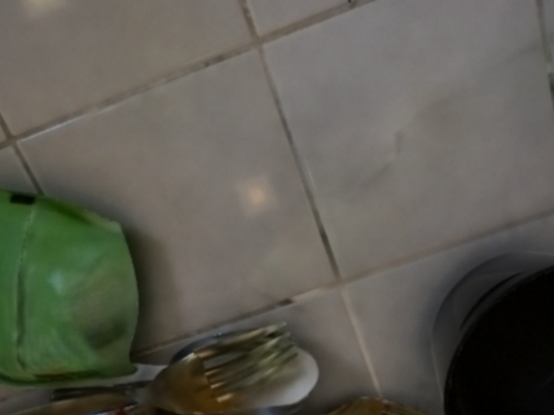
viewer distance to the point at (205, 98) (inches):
6.7
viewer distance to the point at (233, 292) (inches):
7.4
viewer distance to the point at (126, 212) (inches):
7.1
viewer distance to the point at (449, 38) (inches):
6.5
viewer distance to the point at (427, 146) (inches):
6.9
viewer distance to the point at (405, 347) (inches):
7.6
